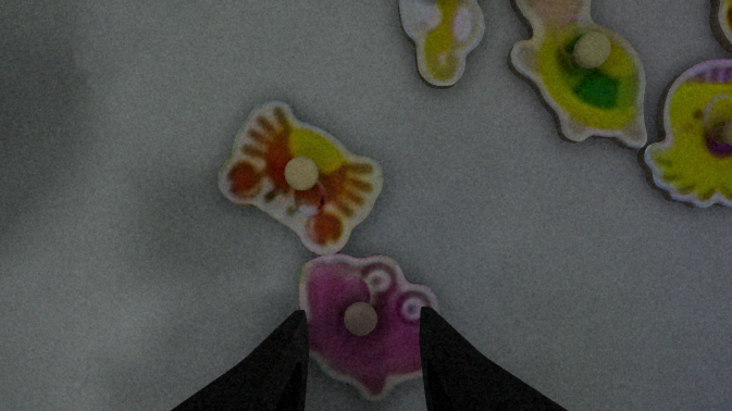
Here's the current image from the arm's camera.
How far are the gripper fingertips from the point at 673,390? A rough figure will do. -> 5 in in a straight line.
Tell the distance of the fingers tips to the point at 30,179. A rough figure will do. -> The fingertips are 6 in from the point at 30,179.
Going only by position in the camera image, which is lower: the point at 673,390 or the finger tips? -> The point at 673,390 is lower in the camera image.
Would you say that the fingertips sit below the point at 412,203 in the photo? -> Yes.
